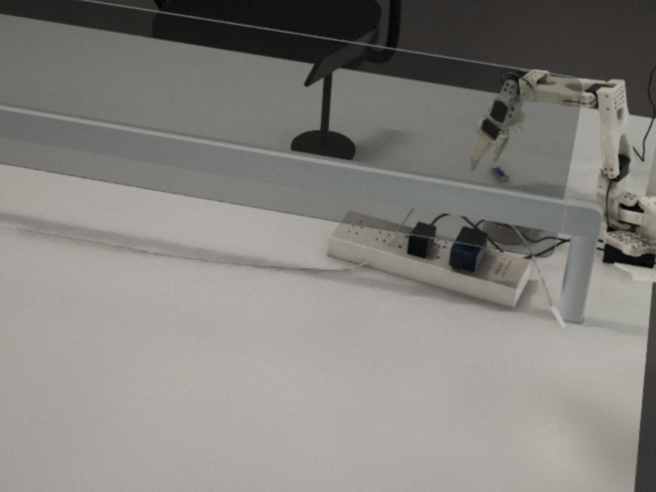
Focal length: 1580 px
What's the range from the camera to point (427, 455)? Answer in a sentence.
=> The distance between the lens and point (427, 455) is 2.08 m.
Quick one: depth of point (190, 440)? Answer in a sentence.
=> The depth of point (190, 440) is 2.08 m.
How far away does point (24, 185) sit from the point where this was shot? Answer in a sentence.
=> The photo places point (24, 185) at a depth of 2.54 m.
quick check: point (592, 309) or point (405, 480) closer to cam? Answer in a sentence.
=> Looking at point (592, 309) and point (405, 480), what sits nearer the lens is point (405, 480).
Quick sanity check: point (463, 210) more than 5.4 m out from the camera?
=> no
